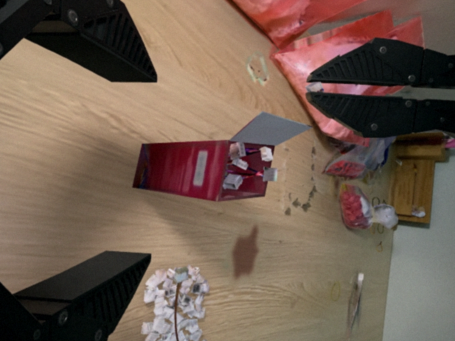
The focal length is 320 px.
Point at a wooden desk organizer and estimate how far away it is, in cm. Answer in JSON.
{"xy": [417, 159], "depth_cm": 76.2}
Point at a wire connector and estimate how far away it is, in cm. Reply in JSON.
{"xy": [268, 157], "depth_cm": 22.5}
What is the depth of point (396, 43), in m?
0.219
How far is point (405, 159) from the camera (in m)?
0.780
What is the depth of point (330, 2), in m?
0.375
